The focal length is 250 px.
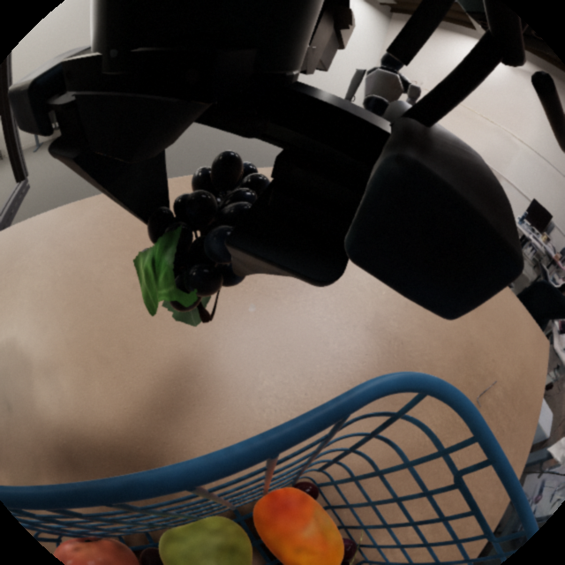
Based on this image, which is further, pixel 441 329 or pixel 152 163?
pixel 441 329

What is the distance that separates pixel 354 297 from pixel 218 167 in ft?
0.986

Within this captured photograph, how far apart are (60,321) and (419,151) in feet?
1.236

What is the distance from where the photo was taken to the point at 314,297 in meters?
0.348

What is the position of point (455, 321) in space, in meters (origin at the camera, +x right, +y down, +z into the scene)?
(0.324, 0.074, 0.378)

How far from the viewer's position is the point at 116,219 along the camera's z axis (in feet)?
1.222

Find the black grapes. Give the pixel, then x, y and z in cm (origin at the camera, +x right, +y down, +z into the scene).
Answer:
[220,204], at (-3.4, -4.2, 12.6)

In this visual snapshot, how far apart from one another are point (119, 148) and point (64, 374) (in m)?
0.295

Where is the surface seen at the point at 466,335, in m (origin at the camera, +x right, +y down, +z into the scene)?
(0.343, 0.099, 0.361)

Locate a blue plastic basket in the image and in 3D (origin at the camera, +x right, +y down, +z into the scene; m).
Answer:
(252, 452), at (-0.010, 0.053, 0.064)

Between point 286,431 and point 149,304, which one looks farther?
point 149,304

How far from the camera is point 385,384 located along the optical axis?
3.53 inches

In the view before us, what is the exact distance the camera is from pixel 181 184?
1.591ft

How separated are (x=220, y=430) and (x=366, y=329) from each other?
0.757 feet

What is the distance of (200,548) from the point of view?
0.085m

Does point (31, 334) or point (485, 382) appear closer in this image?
point (31, 334)

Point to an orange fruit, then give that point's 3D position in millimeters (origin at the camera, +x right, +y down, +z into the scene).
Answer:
(300,542), at (13, 191, 107)

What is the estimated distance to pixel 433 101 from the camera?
0.121ft

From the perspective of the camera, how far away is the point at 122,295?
10.99 inches

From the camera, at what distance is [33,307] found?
8.72 inches
